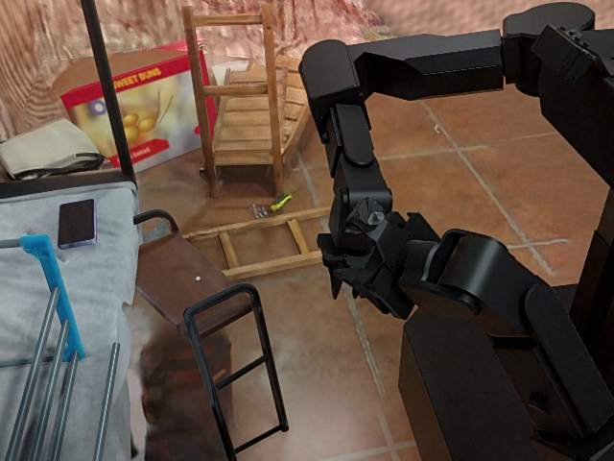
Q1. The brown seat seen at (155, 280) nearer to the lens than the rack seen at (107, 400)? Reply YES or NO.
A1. NO

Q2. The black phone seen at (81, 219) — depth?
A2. approximately 1.4 m

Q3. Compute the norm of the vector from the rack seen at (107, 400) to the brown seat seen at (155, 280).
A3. approximately 0.4 m

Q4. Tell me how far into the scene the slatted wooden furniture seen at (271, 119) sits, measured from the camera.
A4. approximately 2.0 m

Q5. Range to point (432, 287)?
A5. approximately 0.6 m

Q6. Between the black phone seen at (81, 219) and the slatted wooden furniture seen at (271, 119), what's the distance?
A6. approximately 0.8 m

